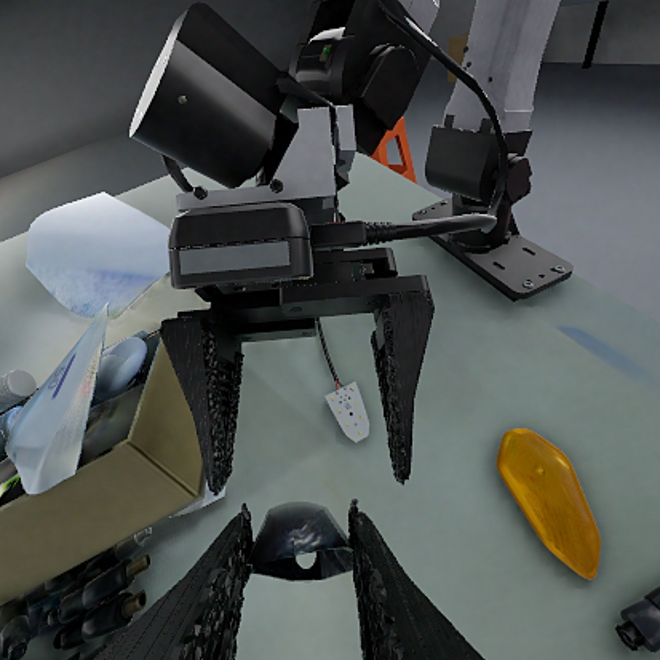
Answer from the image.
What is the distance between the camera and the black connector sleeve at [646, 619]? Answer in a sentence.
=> I'd estimate 20.0 centimetres.
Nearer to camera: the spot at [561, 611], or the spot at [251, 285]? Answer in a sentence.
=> That's the spot at [251, 285].
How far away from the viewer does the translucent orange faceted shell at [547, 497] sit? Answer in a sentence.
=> Its depth is about 23.4 centimetres.
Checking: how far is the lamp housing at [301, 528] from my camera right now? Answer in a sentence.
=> The camera is 10.1 centimetres from the lamp housing at [301, 528].
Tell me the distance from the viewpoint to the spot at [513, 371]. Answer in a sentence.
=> Its depth is about 29.5 centimetres.
